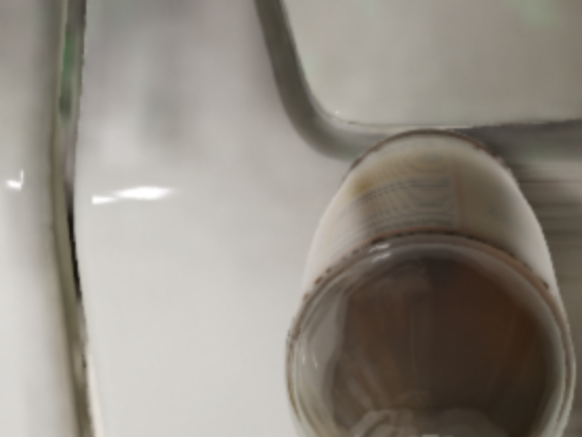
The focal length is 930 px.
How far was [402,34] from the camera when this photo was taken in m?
0.336

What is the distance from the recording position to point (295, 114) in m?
0.338

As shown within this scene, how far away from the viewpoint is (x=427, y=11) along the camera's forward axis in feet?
1.102

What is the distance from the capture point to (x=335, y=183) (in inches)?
12.95

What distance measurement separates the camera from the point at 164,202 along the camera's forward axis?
0.337 meters

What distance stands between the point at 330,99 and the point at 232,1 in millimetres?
52

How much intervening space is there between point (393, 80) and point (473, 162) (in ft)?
0.245

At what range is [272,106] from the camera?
336 millimetres

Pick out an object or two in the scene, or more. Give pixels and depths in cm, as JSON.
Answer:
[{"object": "bottle", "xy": [446, 265], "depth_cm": 19.6}]

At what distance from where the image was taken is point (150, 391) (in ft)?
1.178

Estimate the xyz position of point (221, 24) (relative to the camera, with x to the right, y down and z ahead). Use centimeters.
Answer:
(-2.4, -7.0, 34.4)

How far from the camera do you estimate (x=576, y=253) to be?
12.62 inches

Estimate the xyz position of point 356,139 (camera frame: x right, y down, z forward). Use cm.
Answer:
(2.4, -2.9, 34.3)
